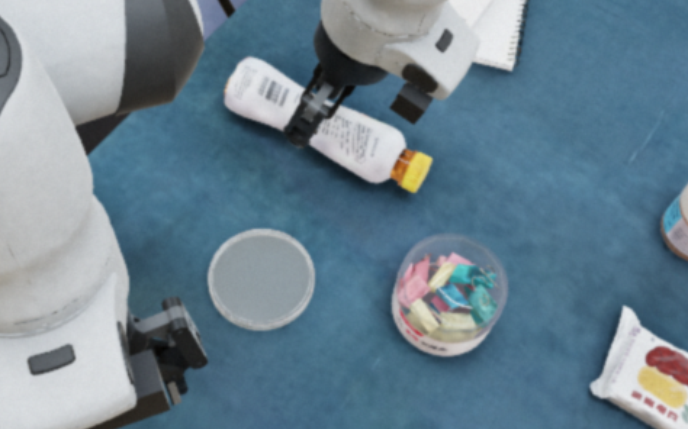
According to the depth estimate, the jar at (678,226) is 80.1 centimetres from the camera.
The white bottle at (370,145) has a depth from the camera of 79.8 centimetres.
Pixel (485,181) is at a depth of 85.5 centimetres.
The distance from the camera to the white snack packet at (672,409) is 72.8 centimetres.
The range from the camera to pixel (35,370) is 39.8 centimetres.
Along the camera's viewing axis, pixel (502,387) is 75.3 centimetres out.
